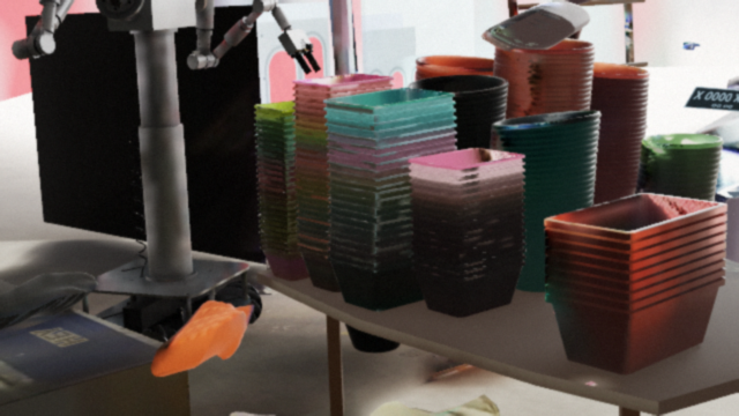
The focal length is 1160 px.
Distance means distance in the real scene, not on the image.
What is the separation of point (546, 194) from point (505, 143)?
17.8 centimetres

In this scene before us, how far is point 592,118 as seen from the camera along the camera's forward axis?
311.8cm

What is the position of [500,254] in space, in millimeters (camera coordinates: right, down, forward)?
(348, 124, 3068)

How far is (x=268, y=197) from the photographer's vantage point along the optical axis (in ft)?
11.19

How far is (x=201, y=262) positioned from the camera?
442.5 cm

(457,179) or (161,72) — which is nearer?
(457,179)

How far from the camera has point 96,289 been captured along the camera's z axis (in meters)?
4.09

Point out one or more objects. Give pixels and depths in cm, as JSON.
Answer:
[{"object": "teal basket", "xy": [397, 94], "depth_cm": 329.6}, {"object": "green pot", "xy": [665, 141], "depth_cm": 332.3}]

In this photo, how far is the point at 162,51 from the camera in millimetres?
4029

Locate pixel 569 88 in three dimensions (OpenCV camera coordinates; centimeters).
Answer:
(60.5, -36.1, 349.6)

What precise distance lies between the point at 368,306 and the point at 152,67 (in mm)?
1391

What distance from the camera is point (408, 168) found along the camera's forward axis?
3.08m

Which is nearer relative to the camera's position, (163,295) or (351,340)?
(163,295)

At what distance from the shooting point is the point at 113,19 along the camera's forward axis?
381.5 centimetres

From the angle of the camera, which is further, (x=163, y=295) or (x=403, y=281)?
(x=163, y=295)

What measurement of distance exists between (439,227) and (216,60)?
71.78 inches

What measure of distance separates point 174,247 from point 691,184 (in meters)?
1.88

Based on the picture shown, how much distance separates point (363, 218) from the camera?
10.082ft
